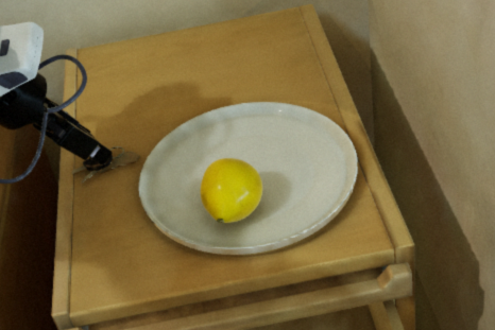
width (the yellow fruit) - 69 millimetres.
